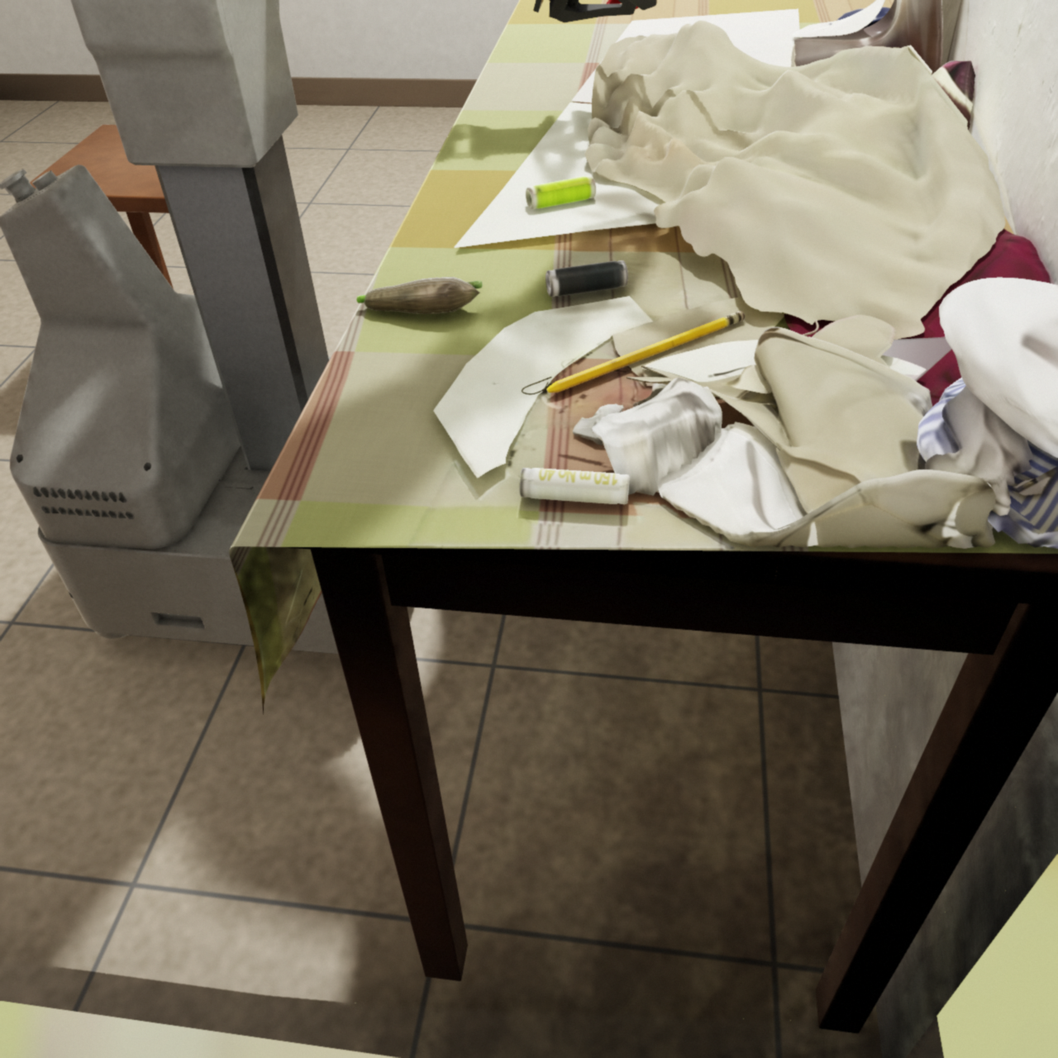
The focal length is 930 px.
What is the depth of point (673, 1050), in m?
1.029
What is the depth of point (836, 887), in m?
1.159
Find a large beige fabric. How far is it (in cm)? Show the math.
Position in the image: (798, 189)
Opposite edges: (586, 157), (1003, 208)
Apparent size = sqrt((1003 - 586)**2 + (208 - 157)**2) = 420 px
Physical size ~ 39.2 cm
Distance = focal length * physical size / apparent size = 930 * 39.2 / 420 = 86.8 cm
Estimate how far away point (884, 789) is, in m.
1.091
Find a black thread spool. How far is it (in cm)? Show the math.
Position in the image: (605, 273)
Opposite edges: (546, 284), (627, 272)
Apparent size = sqrt((627 - 546)**2 + (284 - 272)**2) = 82 px
Physical size ~ 6.7 cm
Distance = focal length * physical size / apparent size = 930 * 6.7 / 82 = 76.0 cm
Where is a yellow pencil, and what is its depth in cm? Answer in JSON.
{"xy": [671, 342], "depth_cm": 70.1}
